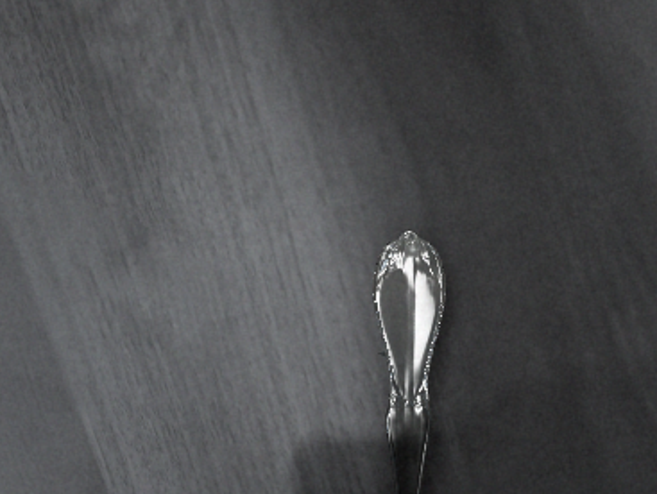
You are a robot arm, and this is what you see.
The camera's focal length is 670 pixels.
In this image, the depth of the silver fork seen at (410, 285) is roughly 17.6 centimetres.
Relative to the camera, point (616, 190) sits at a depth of 17.6 centimetres.
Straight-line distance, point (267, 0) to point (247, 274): 7.0 centimetres.
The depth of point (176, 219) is 18.2 centimetres.
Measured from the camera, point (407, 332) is 17.6 centimetres away.
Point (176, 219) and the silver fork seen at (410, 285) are 6.5 centimetres apart.
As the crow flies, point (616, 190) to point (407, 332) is 6.6 centimetres.
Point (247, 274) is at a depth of 18.2 centimetres.
